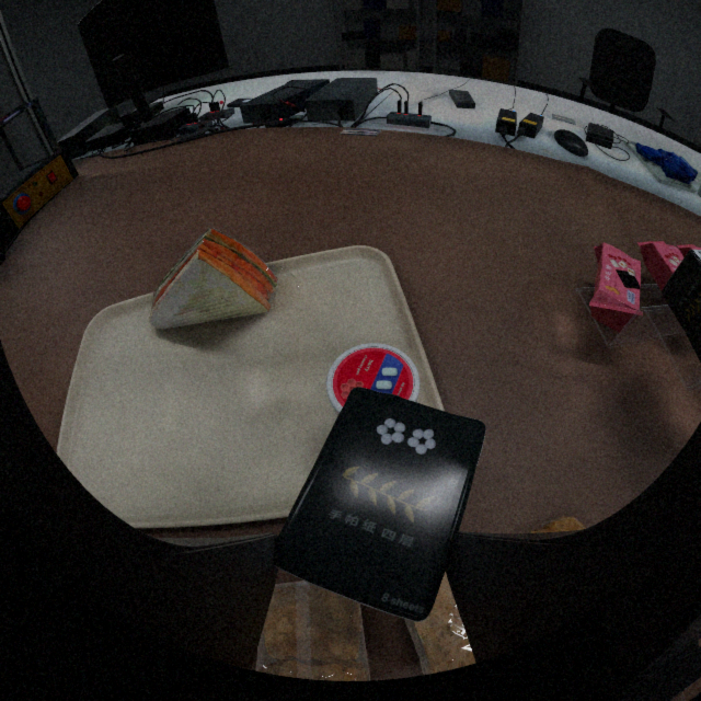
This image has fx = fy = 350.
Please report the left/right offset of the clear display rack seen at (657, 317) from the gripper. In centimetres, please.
23.9 centimetres to the right
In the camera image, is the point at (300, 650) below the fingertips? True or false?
true
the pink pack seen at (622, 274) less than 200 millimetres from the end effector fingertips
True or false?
false
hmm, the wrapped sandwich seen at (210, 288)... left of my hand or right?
left
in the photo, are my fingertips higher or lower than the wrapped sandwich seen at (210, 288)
lower
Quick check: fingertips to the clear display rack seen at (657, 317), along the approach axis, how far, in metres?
0.116 metres
